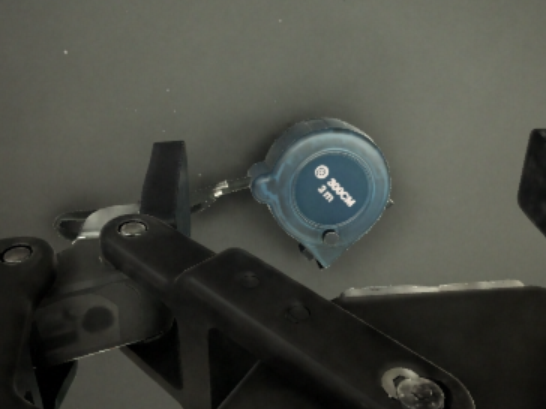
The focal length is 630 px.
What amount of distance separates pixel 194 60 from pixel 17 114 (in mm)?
87

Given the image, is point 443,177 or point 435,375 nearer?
point 435,375

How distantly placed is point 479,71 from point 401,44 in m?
0.047

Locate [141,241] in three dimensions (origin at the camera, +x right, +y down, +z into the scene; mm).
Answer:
(-22, 6, 107)

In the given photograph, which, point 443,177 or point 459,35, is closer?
point 459,35

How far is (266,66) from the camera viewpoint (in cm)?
30.9

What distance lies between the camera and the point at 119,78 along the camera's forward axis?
0.297 metres

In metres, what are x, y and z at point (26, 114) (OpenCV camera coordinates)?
(-0.116, -0.042, 0.294)

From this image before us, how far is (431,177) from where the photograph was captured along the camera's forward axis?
0.345 metres

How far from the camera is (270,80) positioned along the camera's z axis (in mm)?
312

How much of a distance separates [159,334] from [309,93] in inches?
8.61

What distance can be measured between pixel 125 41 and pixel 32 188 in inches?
3.33

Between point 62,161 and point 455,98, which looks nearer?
point 62,161

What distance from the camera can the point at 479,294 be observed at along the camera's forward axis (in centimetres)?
9.8

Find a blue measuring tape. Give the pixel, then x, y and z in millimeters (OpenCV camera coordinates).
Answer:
[308,164], at (16, -19, 292)

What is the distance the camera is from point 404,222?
350mm

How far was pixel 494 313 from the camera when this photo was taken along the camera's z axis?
9.4 cm

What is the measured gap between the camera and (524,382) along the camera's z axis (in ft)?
0.268
